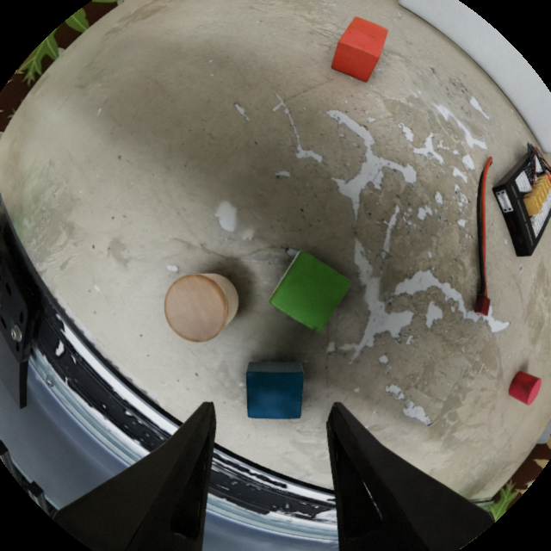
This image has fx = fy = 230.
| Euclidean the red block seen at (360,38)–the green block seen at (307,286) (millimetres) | 175 |
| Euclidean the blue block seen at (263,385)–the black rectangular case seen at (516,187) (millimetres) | 244 |
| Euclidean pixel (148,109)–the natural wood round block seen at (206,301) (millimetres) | 149 |
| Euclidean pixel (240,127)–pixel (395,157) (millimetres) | 100 |
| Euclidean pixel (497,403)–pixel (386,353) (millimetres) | 177 |
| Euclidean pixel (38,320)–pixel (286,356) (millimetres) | 212 |
